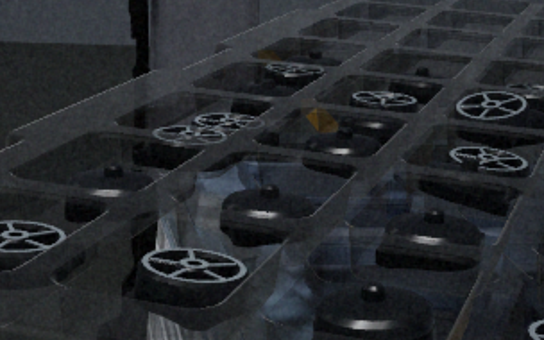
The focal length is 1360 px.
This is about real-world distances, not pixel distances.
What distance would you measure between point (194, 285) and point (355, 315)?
0.027 meters

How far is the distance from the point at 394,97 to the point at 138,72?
1.082 ft

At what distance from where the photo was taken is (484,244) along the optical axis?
26.6 cm

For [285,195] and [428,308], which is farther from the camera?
[285,195]

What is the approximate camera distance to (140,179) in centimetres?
27.4

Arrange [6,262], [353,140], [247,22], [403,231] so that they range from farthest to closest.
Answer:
[247,22], [353,140], [403,231], [6,262]

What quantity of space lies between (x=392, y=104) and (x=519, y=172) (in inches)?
2.62

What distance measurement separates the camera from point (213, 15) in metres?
0.663

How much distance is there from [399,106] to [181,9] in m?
0.315

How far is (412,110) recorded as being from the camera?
1.196ft

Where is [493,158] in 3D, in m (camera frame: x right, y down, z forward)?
(0.050, -0.003, 0.309)

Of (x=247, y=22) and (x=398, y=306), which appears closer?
(x=398, y=306)

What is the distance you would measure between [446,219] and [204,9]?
0.416 metres

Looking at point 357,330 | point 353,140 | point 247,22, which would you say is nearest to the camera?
point 357,330

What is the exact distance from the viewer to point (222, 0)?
0.662 meters

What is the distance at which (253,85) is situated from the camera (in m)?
0.376

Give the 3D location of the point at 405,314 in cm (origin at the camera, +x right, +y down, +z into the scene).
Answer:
(2.0, 2.2, 20.7)

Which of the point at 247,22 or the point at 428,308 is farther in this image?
the point at 247,22

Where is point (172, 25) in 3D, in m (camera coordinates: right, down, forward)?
(-0.049, -0.071, 0.663)

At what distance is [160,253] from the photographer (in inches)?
9.02

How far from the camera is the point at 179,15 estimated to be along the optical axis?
66.2cm

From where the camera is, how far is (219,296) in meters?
0.218

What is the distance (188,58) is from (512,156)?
37.2 centimetres
